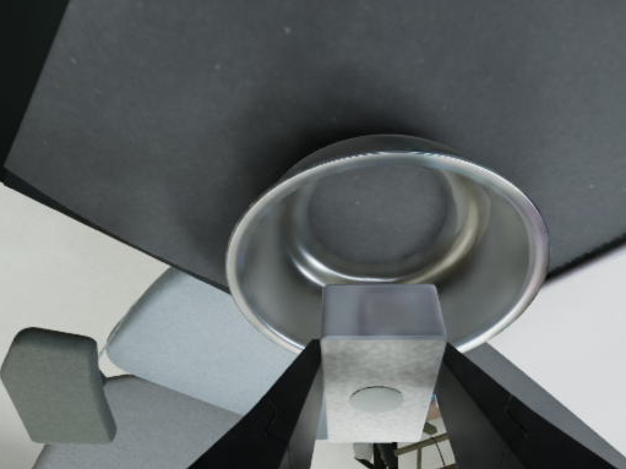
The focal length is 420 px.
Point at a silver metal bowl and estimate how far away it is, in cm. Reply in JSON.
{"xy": [494, 240], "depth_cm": 19.6}
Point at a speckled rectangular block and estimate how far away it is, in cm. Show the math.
Location: (371, 347)
Edges: (322, 363), (440, 363)
Span in the image = 440 − 322 = 118 px
True span ≈ 3.5 cm
Distance = focal length × true span ÷ span in the image = 420 × 3.5 ÷ 118 = 12.5 cm
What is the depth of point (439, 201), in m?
0.202
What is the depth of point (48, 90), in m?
0.165
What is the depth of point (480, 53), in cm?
15.6
